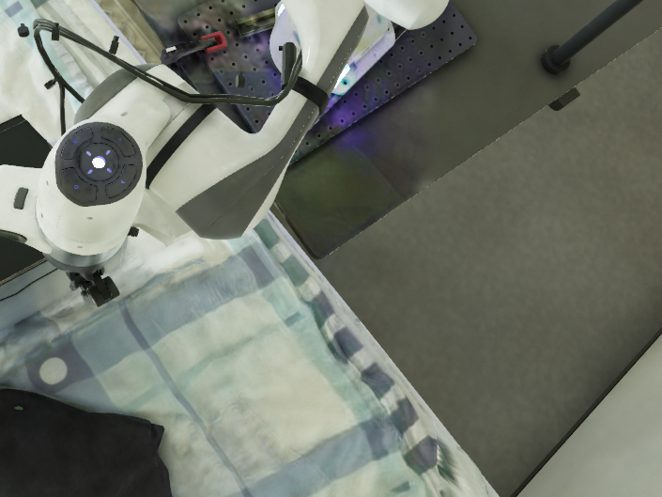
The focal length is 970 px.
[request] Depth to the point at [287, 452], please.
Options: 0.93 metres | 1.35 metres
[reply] 1.35 metres
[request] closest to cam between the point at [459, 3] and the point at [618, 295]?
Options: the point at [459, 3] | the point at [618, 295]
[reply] the point at [459, 3]
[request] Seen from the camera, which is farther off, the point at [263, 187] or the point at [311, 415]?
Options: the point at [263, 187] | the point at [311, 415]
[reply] the point at [311, 415]
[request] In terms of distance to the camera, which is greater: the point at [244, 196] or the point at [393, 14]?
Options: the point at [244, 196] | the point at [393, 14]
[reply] the point at [393, 14]
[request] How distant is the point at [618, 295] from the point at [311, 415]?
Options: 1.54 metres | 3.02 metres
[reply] 1.54 metres
